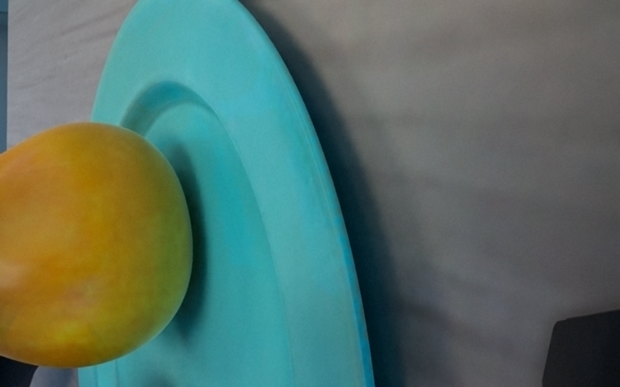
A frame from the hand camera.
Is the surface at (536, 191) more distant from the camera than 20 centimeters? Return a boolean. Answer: false
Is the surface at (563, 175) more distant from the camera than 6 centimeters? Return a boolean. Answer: true
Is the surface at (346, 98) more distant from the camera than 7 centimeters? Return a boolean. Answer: true
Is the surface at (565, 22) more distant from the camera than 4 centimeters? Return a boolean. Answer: true
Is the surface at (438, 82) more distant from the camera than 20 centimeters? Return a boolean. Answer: false
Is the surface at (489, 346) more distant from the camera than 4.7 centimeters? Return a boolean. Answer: true
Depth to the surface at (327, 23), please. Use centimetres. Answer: The surface at (327, 23) is at a depth of 16 centimeters.
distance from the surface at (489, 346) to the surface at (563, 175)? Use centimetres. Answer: The Euclidean distance from the surface at (489, 346) to the surface at (563, 175) measures 3 centimeters.
